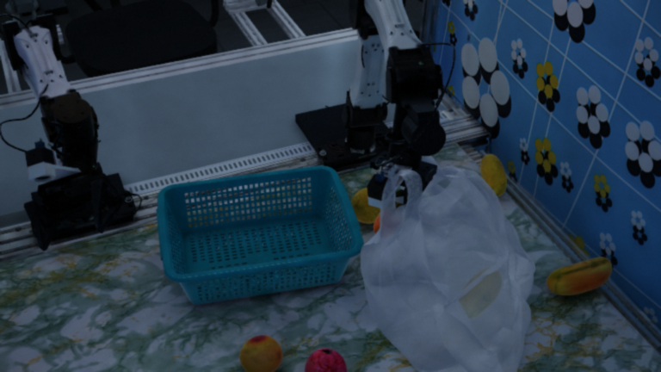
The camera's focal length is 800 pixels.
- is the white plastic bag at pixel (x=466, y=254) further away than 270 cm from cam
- no
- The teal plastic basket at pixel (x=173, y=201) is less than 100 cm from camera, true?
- no
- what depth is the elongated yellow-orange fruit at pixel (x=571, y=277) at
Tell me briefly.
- Around 144 cm.
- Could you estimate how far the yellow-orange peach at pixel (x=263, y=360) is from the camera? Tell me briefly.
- 128 cm from the camera.
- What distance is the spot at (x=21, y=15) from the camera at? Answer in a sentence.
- The camera is 192 cm from the spot at (x=21, y=15).
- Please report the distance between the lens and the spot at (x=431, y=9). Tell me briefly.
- Maybe 193 cm.
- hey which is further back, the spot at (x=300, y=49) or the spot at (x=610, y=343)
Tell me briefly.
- Farther: the spot at (x=300, y=49)
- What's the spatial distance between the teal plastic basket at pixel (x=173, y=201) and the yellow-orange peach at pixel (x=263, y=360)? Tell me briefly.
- Looks like 41 cm.
